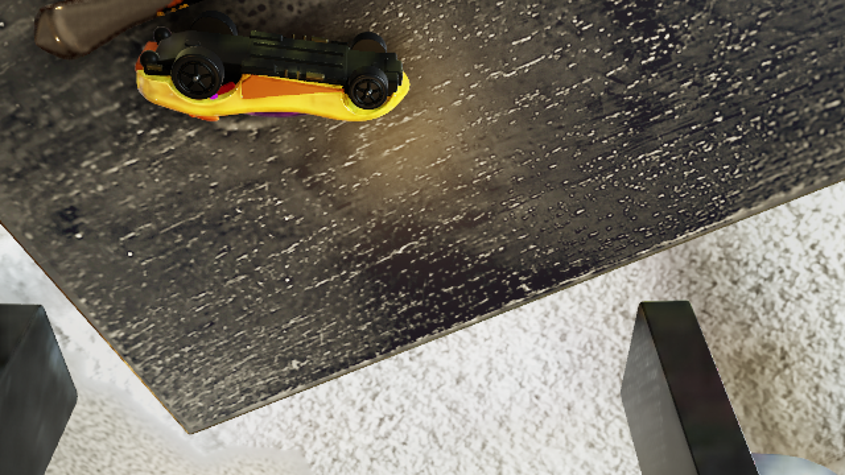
**How far to the side of the end effector does pixel (x=534, y=29) lie?**
4.4 cm right.

**how far forward along the gripper's pointing direction is pixel (x=266, y=397) relative to the finger tips**
10.3 cm.

**Estimate how much forward motion is left before the fingertips come level with pixel (x=534, y=29).**
12.4 cm.

